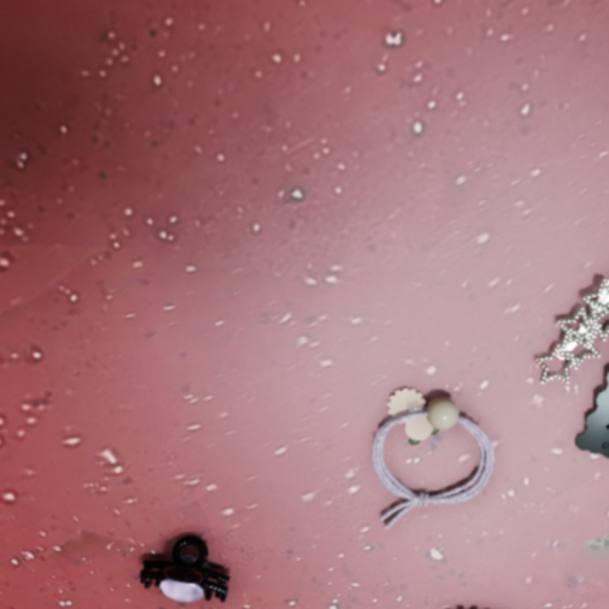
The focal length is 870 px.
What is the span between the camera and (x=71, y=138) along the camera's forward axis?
0.37 m

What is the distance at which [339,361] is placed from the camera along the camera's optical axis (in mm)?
384

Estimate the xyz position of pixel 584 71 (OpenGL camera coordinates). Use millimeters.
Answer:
(112, 91, -359)

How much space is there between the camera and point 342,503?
0.40m

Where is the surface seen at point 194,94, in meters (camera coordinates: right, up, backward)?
(-0.043, 0.082, -0.366)

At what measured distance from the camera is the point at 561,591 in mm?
401

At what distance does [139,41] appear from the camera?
363 millimetres

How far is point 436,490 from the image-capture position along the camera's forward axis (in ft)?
1.29

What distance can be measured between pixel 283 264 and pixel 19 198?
11.3 cm

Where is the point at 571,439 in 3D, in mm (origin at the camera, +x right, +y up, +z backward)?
(122, -62, -387)

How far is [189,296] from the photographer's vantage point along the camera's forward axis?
0.38m

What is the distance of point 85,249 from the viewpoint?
379mm

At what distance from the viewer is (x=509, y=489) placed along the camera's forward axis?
1.288 feet

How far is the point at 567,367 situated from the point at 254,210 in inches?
5.94
